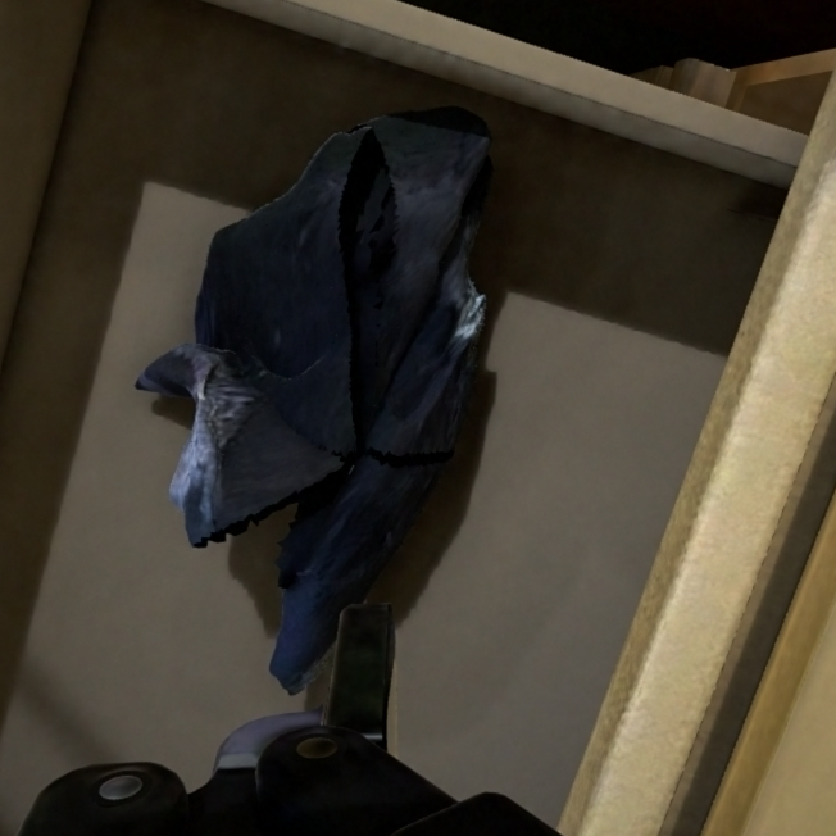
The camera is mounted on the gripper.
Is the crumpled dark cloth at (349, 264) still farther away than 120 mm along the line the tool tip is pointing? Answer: Yes.
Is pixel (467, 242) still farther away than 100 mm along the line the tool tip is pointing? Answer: Yes.
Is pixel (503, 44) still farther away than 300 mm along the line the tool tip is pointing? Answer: No.
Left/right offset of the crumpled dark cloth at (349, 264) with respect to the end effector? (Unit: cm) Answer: Left 5.6 cm.
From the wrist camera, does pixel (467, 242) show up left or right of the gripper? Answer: Left.
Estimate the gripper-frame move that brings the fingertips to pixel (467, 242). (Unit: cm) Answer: Left 2.3 cm, up 4.4 cm, forward 16.2 cm.
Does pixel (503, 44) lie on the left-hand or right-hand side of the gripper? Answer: Left.
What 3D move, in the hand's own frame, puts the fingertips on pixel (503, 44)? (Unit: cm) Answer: Left 1.6 cm, up 9.5 cm, forward 12.9 cm.
